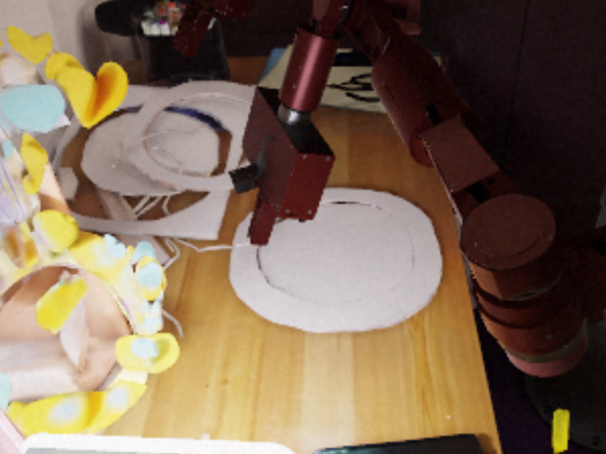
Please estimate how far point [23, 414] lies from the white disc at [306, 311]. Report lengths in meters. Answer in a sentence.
The vector from point [23, 414] to the white disc at [306, 311] has a length of 0.321 metres.
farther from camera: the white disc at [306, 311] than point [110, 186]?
No.
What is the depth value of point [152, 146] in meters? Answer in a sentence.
The image puts point [152, 146] at a depth of 1.084 metres.
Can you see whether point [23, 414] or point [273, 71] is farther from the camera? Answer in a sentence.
In terms of distance to the camera, between point [23, 414] and point [273, 71] the larger belongs to point [273, 71].
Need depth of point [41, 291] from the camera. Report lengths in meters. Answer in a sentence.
Along the camera's viewing axis, point [41, 291] is 0.758 metres out.
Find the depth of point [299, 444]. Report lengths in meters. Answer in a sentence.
The depth of point [299, 444] is 0.686 metres.
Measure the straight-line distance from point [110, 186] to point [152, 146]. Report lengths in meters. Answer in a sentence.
Taking depth into account, point [110, 186] and point [152, 146] are 0.102 metres apart.
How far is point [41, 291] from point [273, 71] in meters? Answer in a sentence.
The distance from point [41, 291] to point [273, 71] is 0.682 metres.
